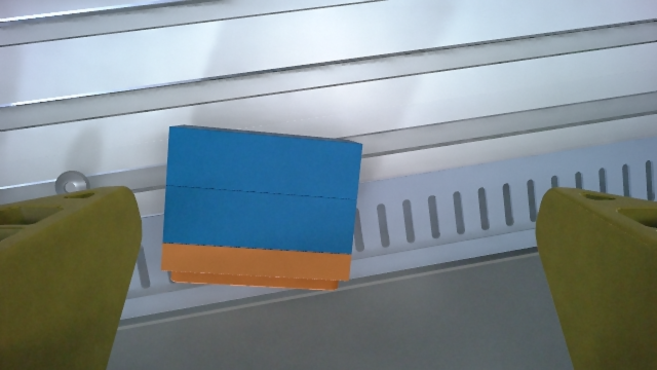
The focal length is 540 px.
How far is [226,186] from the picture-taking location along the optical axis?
17.7cm

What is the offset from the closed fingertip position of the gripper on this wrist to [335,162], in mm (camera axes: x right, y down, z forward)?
(0, -12, 63)

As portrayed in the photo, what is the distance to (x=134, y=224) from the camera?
12.0cm

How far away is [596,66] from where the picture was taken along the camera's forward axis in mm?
224

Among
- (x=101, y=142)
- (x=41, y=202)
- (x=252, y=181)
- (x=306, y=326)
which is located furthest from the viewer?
(x=306, y=326)

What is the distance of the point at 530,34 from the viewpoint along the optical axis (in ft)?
0.717

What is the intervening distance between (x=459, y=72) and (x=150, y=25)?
12.4 centimetres

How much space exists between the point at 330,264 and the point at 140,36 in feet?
0.361

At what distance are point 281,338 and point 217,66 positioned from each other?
4.46 inches

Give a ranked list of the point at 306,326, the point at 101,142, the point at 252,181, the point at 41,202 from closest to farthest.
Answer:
the point at 41,202, the point at 252,181, the point at 101,142, the point at 306,326

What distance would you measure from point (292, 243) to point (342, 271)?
2.0cm

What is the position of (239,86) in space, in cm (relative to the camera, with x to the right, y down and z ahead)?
(-3.6, -3.9, 21.6)

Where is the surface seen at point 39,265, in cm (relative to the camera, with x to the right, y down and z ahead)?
(-4.5, 1.3, 8.4)

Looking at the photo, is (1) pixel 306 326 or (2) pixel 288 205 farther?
(1) pixel 306 326

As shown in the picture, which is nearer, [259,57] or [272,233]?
[272,233]

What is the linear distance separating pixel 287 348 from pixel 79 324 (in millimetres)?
138

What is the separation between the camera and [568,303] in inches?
4.28

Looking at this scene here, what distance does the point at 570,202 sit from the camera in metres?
0.106

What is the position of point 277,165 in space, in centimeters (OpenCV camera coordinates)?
(-1.7, -0.6, 17.8)

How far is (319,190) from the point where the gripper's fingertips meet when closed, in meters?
0.064

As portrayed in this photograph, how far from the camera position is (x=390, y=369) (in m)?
0.231

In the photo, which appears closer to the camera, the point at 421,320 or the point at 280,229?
the point at 280,229

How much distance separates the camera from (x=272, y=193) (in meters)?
0.179

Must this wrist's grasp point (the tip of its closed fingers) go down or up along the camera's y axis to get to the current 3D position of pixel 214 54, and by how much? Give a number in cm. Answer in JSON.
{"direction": "up", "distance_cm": 5.5}

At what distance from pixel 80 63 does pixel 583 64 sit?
0.200 meters

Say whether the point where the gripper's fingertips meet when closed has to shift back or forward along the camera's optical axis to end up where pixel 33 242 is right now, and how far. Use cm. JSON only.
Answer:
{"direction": "back", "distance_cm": 3.6}

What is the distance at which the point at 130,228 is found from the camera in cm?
11.8
